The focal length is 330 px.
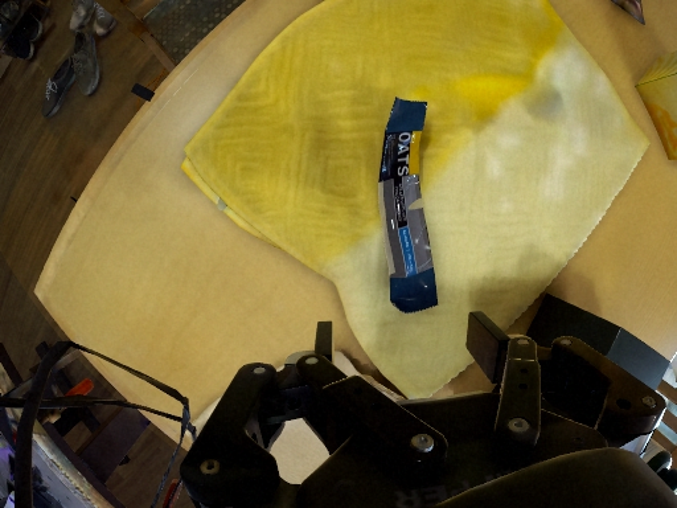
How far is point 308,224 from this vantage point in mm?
258

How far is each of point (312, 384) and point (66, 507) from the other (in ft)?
1.810

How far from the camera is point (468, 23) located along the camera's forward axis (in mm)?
235

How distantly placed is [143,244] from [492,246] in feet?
1.038

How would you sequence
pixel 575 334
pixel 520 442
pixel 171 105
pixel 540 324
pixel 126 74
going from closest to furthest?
pixel 520 442, pixel 575 334, pixel 171 105, pixel 540 324, pixel 126 74

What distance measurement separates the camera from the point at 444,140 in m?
0.253

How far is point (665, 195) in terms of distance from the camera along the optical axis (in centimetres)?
27.8

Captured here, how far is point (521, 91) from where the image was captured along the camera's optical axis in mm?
246

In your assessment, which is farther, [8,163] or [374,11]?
[8,163]

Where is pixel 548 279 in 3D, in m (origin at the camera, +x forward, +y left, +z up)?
(0.274, -0.202, -0.025)

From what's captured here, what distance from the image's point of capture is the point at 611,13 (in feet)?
0.787

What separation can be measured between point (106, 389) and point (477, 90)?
162.1 cm

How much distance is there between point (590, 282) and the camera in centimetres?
29.0

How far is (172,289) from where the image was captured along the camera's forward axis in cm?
27.9

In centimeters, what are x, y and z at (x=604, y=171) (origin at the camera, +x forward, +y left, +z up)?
(26.0, -27.9, 8.7)

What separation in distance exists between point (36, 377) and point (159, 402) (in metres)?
0.297

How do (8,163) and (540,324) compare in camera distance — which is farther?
(8,163)
